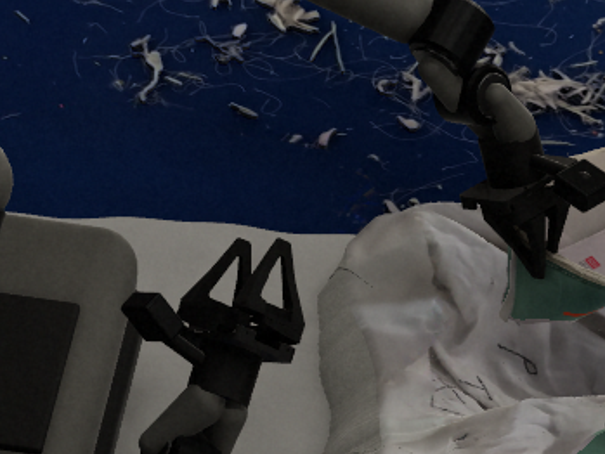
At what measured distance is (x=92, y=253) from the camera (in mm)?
4213

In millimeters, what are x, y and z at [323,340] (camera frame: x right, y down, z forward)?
(21, 112, 4423)

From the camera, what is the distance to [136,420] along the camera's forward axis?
4335mm

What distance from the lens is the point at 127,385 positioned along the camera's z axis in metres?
4.238

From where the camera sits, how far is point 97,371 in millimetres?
4116

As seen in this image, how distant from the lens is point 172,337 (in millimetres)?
3818

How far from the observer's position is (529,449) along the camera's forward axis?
4.088 metres

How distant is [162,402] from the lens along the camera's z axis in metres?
4.354

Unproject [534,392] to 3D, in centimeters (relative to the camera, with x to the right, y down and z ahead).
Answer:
(22.7, 16.2, 437.4)

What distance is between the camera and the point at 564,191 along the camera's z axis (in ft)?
13.472

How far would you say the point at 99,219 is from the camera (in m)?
4.553

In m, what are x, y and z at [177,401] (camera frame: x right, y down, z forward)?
(-0.108, 0.150, 3.853)
